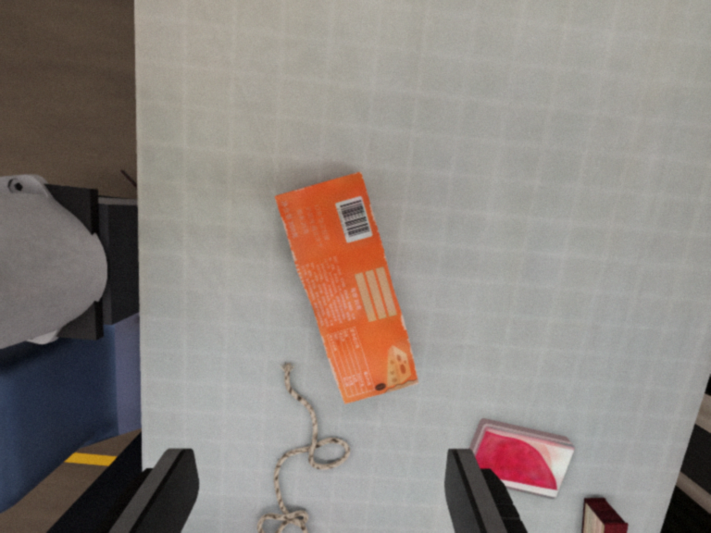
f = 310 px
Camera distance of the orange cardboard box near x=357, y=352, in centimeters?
I'd estimate 31.6 centimeters.
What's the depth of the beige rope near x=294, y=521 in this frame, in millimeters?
The camera is 398 millimeters from the beige rope near x=294, y=521.
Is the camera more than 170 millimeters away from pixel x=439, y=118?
Yes.
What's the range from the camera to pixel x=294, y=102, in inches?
That's 12.7 inches.
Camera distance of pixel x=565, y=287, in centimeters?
Its depth is about 36.4 centimeters.
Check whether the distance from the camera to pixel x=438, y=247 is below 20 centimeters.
No.
